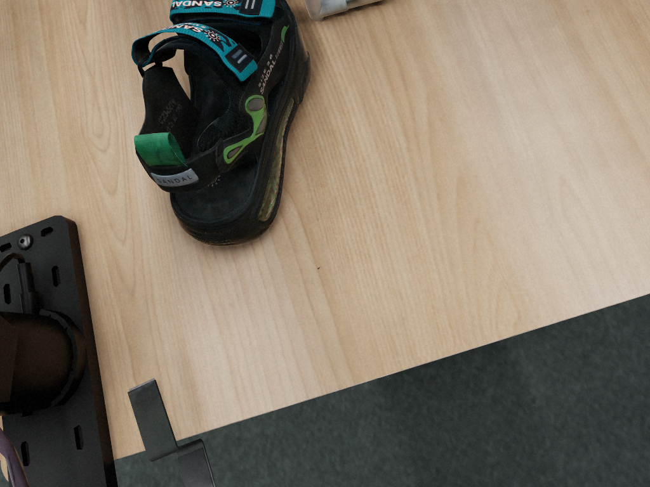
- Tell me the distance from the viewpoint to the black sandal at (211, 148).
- 26.2 centimetres
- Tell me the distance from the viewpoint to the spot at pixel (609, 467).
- 79.8 centimetres
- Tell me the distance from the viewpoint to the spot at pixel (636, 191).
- 28.2 centimetres
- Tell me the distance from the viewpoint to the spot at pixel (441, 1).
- 33.5 centimetres
